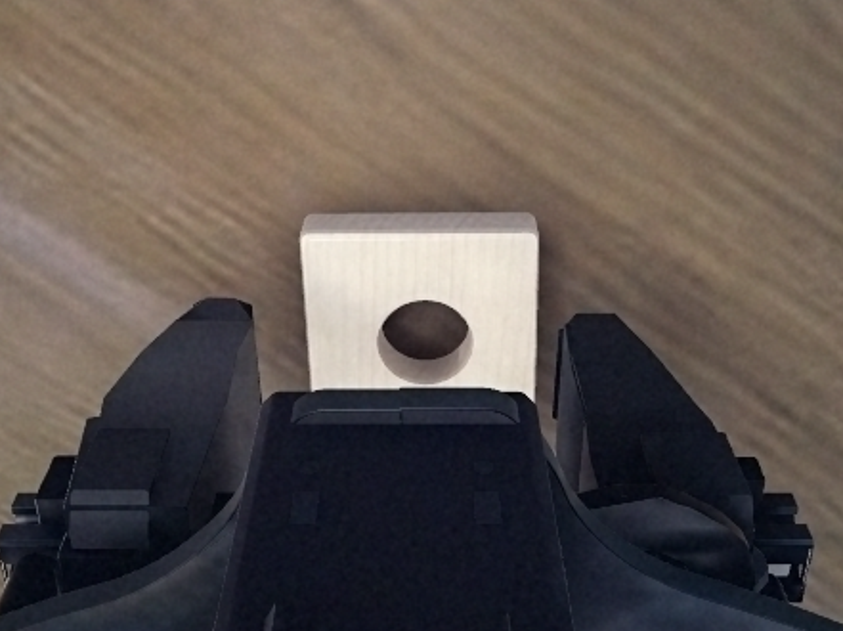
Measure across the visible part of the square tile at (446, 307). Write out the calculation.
Real size ≈ 4.3 cm
Edges: (303, 307), (536, 307)
Size in the image = 536 - 303 = 233 px
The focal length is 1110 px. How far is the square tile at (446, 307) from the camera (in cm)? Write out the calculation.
Depth = focal length × real size / size in the image = 1110 × 4.3 / 233 = 20.5 cm
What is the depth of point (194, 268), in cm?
21.0
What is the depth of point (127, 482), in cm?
13.1
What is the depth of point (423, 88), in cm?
19.5
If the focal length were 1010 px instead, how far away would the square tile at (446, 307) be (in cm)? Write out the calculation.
Depth = focal length × real size / size in the image = 1010 × 4.3 / 233 = 18.6 cm
